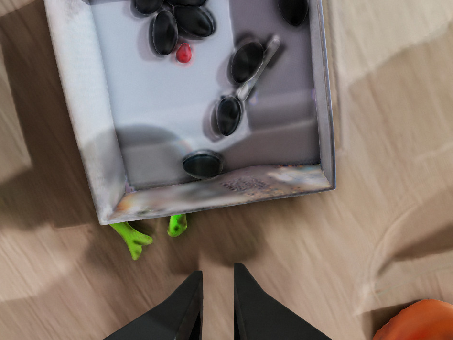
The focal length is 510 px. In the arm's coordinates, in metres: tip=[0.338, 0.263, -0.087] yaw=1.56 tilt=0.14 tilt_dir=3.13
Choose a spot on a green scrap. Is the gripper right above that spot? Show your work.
Green scrap: pixel (177, 229)
Where the gripper would land: (219, 268)
Offset right in the image ~ -0.014 m
Offset up in the image ~ 0.017 m
Image right, in the arm's axes = (cos(yaw), sin(yaw)) = (cos(1.56), sin(1.56)) = (0.011, 1.000)
Image up, in the arm's axes = (-sin(yaw), cos(yaw)) = (-1.000, 0.011)
Move = offset right * image right + offset up * image up = -0.014 * (0.011, 1.000) + 0.017 * (-1.000, 0.011) = (-0.017, -0.014) m
New position = tip + move = (0.338, 0.263) + (-0.017, -0.014) = (0.321, 0.249) m
Length of the move = sqrt((-0.017)**2 + (-0.014)**2) = 0.022 m
Lined up (within 0.02 m)? 0.022 >= 0.02, so no
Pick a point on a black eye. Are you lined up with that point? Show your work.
Black eye: pixel (240, 70)
Where the gripper would land: (219, 268)
Offset right in the image ~ 0.007 m
Offset up in the image ~ 0.071 m
Image right, in the arm's axes = (cos(yaw), sin(yaw)) = (cos(1.56), sin(1.56)) = (0.011, 1.000)
Image up, in the arm's axes = (-sin(yaw), cos(yaw)) = (-1.000, 0.011)
Move = offset right * image right + offset up * image up = 0.007 * (0.011, 1.000) + 0.071 * (-1.000, 0.011) = (-0.071, 0.008) m
New position = tip + move = (0.338, 0.263) + (-0.071, 0.008) = (0.267, 0.271) m
Length of the move = sqrt((-0.071)**2 + 0.008**2) = 0.071 m
Lined up (within 0.02 m)? 0.071 >= 0.02, so no
